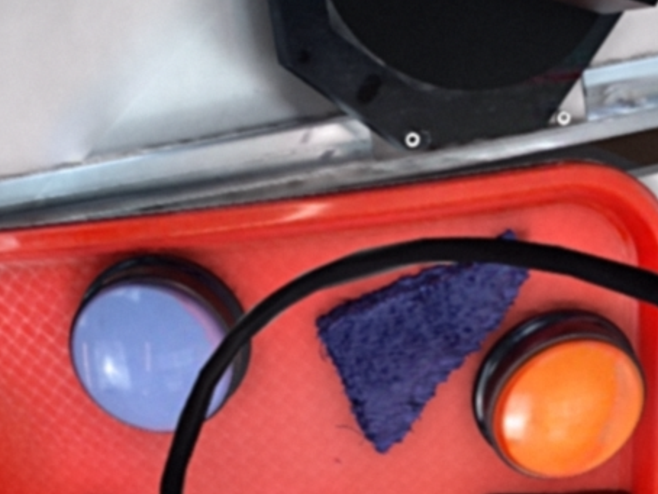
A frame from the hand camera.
The photo places point (368, 441) at a depth of 329 mm.
The camera sees the orange button at (550, 394) at a depth of 288 mm.
From where the picture was taken, the dark blue folded cloth at (405, 333) is about 306 mm away.
The depth of point (652, 236) is 290 mm.
As the crow flies, the orange button at (550, 394) to the dark blue folded cloth at (405, 333) is 68 mm.
